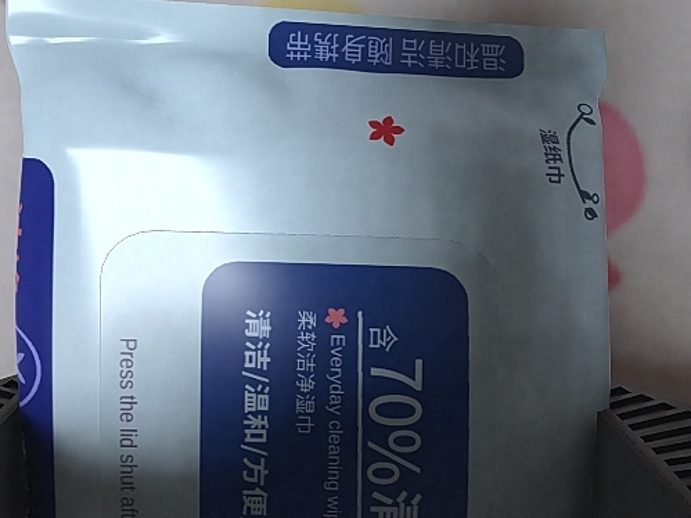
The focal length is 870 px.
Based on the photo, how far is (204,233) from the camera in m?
0.14

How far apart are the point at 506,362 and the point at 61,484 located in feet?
0.25

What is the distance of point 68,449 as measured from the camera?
0.15 metres

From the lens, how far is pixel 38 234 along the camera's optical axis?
14.2 cm

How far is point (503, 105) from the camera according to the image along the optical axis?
148 millimetres

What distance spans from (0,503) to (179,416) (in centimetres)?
3.2

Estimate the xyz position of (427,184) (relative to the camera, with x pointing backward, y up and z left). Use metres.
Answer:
(-0.143, 0.012, -0.013)

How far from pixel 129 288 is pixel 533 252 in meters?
0.07

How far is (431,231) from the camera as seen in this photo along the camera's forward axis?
0.14 metres

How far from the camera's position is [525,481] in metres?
0.15

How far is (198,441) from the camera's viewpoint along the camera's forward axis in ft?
0.48

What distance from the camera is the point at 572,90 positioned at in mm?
151

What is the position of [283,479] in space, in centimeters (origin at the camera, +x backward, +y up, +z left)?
(-14.6, -3.7, 1.0)

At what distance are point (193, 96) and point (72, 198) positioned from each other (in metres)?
0.03

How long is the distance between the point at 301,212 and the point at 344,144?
0.01 metres

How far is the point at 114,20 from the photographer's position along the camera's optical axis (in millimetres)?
145

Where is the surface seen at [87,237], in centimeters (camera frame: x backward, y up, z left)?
(-14.2, 0.4, 4.2)

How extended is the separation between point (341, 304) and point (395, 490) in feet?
0.11
